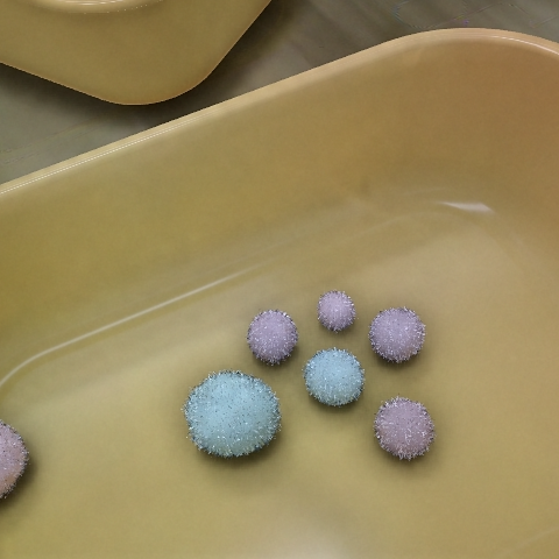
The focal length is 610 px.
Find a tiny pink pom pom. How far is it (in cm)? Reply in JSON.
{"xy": [328, 309], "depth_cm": 21.1}
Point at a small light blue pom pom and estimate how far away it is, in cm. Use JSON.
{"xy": [332, 367], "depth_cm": 19.2}
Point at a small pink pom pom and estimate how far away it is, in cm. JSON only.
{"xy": [393, 328], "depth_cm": 19.8}
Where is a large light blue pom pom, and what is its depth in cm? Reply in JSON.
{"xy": [250, 418], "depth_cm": 18.1}
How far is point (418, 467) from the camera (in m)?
0.190
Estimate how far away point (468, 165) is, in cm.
23.3
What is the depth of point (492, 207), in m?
0.234
